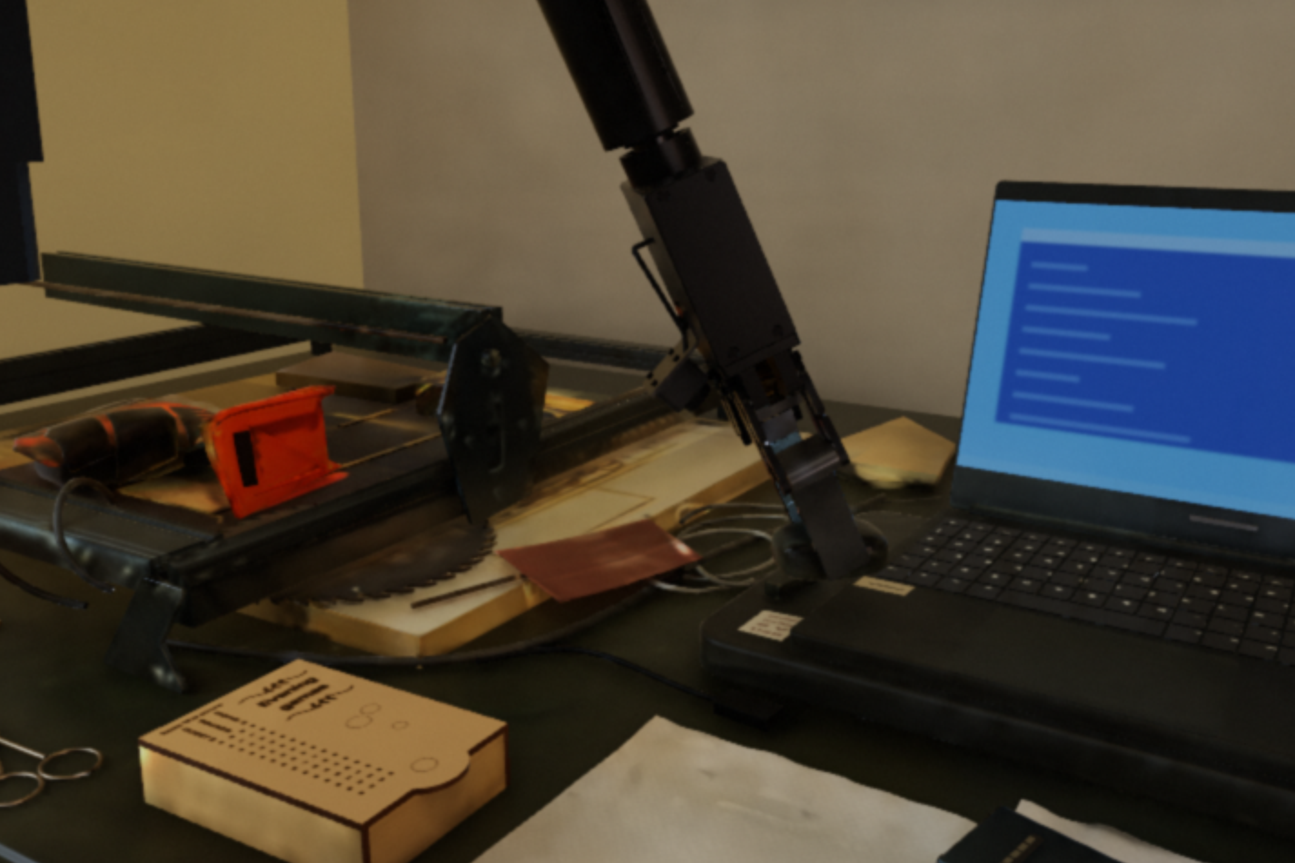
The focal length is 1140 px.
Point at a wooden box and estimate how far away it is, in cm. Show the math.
Location: (336, 765)
Edge pixels: (166, 725), (466, 817)
Size in pixels = √((466 − 166)² + (817 − 725)²) = 314 px
Actual size ≈ 14.1 cm
Distance = focal length × actual size ÷ size in pixels = 1140 × 14.1 ÷ 314 = 51.2 cm
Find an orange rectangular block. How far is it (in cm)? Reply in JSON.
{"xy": [291, 438], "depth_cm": 83.4}
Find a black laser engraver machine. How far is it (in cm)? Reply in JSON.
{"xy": [168, 578], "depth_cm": 59.7}
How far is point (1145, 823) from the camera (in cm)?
48.5
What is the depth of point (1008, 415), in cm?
78.1
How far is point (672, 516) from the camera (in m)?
0.823
